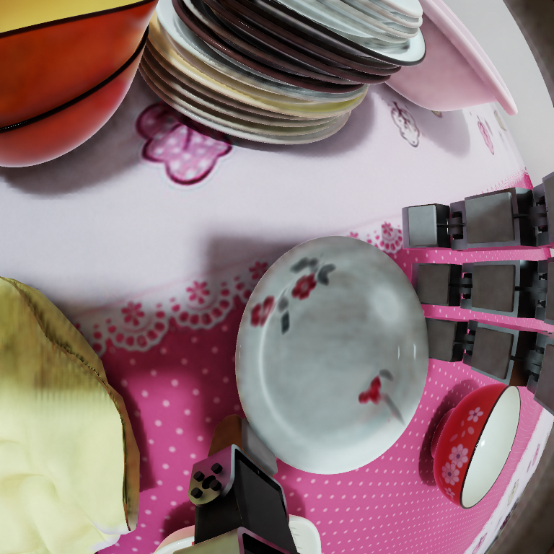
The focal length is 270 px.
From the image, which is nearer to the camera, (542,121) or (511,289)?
(511,289)

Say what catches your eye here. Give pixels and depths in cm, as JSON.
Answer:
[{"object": "orange bowl", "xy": [69, 128], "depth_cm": 8.9}, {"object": "dark brown plate", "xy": [341, 53], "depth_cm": 10.2}, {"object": "red bowl", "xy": [478, 448], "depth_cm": 21.3}, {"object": "flowered plate", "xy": [348, 394], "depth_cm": 15.6}]

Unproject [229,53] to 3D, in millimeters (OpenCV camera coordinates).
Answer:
(-25, -117, 109)

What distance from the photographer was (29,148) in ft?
0.263

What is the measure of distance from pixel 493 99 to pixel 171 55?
323mm

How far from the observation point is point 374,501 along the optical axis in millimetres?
179

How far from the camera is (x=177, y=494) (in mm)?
122

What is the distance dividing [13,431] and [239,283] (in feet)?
0.482

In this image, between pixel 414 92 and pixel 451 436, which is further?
pixel 414 92

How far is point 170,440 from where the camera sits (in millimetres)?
129

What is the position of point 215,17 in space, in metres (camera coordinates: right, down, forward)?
(-0.041, -0.171, 0.120)

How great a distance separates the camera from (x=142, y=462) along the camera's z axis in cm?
11.9

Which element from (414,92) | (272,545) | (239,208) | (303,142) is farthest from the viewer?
(414,92)

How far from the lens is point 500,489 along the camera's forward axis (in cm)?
32.7

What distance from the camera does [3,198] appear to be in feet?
0.345

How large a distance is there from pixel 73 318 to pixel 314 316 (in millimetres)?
136

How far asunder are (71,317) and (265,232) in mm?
125

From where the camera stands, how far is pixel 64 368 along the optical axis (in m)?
0.087
